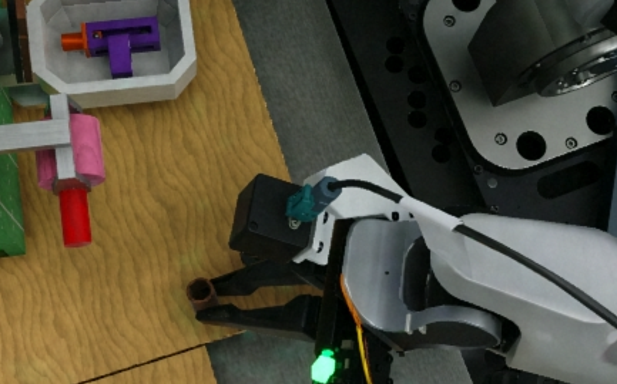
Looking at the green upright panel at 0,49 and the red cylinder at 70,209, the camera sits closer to the red cylinder.
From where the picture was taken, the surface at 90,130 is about 0.509 m away.
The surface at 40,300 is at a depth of 0.617 m.
